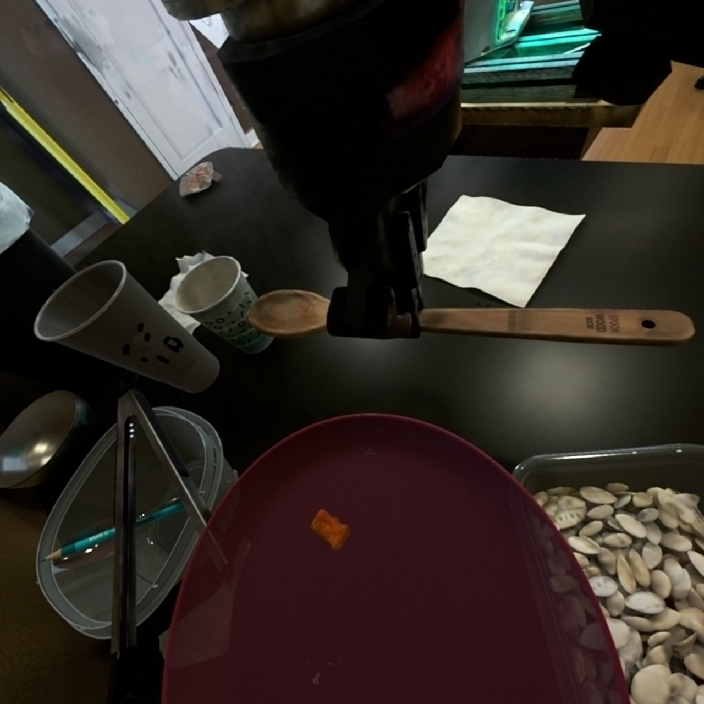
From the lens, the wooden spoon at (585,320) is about 18.3 centimetres away.
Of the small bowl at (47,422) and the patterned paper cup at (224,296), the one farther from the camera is the small bowl.
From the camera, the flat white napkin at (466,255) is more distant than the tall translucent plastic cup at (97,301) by 7.1 centimetres.
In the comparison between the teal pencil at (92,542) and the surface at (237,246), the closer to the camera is the teal pencil at (92,542).
